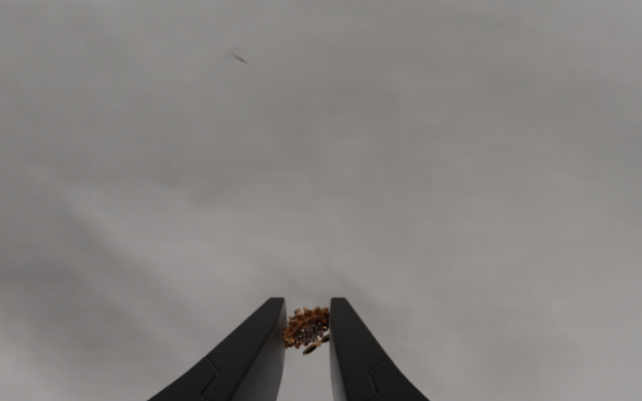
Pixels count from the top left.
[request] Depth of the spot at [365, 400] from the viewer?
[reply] 10.8 cm.
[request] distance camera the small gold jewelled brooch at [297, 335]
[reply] 15.3 cm.
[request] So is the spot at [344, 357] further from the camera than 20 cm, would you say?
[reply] No.
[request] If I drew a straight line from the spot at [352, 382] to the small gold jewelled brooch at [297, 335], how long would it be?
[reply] 4.1 cm.
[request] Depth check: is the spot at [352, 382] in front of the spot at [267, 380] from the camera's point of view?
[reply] Yes.
